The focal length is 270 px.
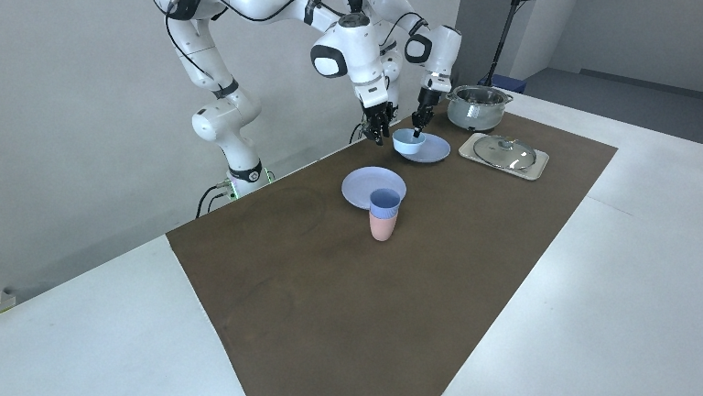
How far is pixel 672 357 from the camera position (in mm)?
559

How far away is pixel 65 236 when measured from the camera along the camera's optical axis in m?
1.165

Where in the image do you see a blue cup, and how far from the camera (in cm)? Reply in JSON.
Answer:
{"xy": [381, 204], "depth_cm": 77.5}

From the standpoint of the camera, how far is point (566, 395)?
20.18 inches

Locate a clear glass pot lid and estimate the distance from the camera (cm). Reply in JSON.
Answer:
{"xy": [511, 154], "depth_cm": 105.3}

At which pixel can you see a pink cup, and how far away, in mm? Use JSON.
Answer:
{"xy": [379, 230], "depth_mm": 749}

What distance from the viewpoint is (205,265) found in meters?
0.732

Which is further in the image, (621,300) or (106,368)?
(621,300)

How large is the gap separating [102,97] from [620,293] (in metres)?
1.750

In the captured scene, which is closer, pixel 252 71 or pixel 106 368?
pixel 106 368

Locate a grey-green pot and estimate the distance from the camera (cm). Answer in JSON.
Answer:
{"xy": [488, 119], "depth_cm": 120.8}

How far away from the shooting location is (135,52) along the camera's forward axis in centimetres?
102.6

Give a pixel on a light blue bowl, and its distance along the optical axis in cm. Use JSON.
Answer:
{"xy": [405, 137], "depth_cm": 104.7}

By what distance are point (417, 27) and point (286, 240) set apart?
88.4cm

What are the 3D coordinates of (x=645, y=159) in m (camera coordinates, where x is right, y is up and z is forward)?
(1.204, 0.155, 1.111)

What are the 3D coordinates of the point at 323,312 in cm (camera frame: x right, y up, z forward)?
(-6.5, -26.6, 63.4)

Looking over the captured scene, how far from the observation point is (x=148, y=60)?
1.064 m

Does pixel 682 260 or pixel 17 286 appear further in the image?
pixel 17 286

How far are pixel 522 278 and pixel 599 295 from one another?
172 millimetres

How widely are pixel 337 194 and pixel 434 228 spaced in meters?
0.341

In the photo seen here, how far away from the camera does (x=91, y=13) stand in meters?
0.906

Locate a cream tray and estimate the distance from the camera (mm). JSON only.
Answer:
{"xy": [530, 173], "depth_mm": 1021}

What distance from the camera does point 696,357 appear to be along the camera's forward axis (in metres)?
0.558
